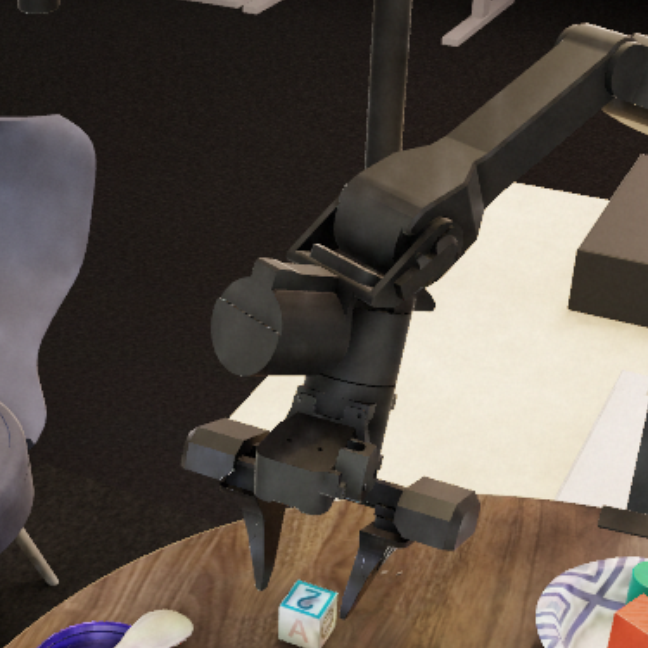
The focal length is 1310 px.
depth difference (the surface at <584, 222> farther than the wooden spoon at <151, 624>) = 1.2m
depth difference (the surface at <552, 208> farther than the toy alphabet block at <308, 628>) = 1.2m
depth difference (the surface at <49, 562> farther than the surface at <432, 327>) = 0.8m
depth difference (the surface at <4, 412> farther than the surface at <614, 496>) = 0.9m
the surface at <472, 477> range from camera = 1.5m
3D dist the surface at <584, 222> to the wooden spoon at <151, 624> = 1.3m
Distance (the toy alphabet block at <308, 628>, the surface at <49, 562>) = 1.8m
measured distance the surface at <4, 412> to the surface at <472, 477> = 1.0m
